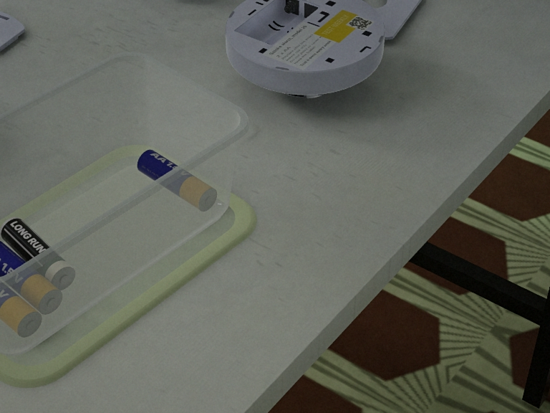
> closer one? point [243, 352] / point [450, 403]
(a) point [450, 403]
(b) point [243, 352]
b
> How much distance lies between point [265, 394] and point [243, 352], point to point?
(a) 1.5 cm
(b) 2.6 cm
b
> Which object lies further away from the lens, point [334, 378] or point [192, 7]?
(a) point [192, 7]
(b) point [334, 378]
b
> From where this photo was taken, how far away is point [265, 394]?
(a) 48.3 cm
(b) 25.1 cm
(c) 13.1 cm
(d) 92.8 cm
a
> I'd like the distance from the camera to point [471, 169].
(a) 195.2 cm
(b) 60.0 cm
(c) 108.2 cm
(d) 33.3 cm
b
> In three-dimensional space, how far apart are point [471, 169] and point [436, 35]?
(a) 28.5 cm
(b) 57.9 cm
(c) 14.1 cm
c
> Give me the range from the camera to point [436, 35].
(a) 40.5 cm
(b) 70.5 cm
(c) 122.8 cm
(d) 213.7 cm
b
